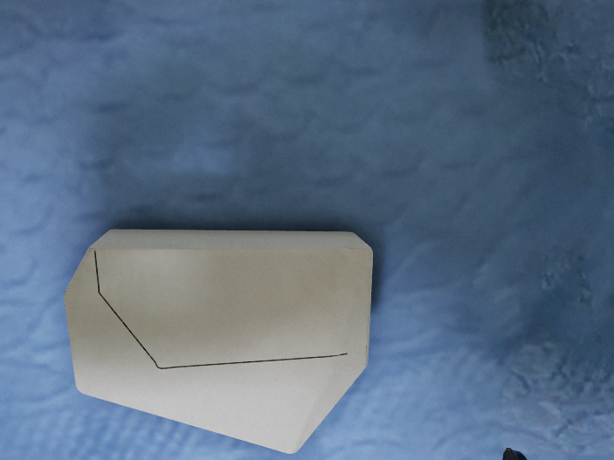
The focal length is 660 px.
The approach-axis offset between the TCP and the spot at pixel (50, 60) is 7cm.
Of the spot at pixel (597, 359) and the spot at pixel (100, 379), the one the claw is nearest to is the spot at pixel (100, 379).
